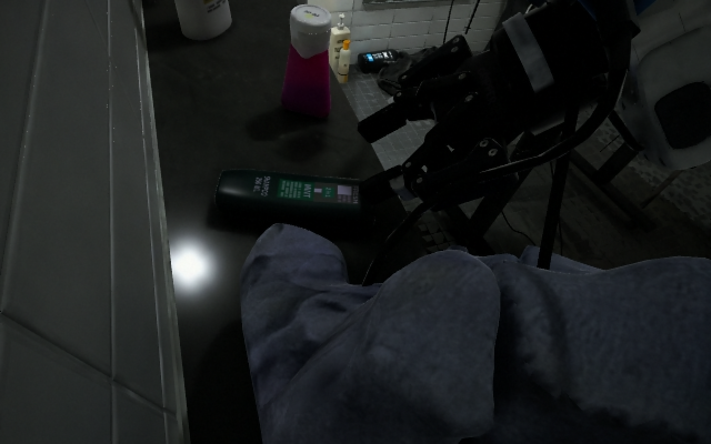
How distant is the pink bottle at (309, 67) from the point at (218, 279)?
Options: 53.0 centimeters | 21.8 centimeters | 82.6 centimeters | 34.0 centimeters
21.8 centimeters

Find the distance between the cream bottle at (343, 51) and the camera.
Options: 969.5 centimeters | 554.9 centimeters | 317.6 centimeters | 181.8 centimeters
181.8 centimeters

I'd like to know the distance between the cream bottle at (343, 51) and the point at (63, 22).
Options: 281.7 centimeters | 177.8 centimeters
177.8 centimeters

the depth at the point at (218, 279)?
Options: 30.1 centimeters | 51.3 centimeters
30.1 centimeters

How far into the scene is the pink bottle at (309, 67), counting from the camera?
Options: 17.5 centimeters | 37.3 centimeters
37.3 centimeters

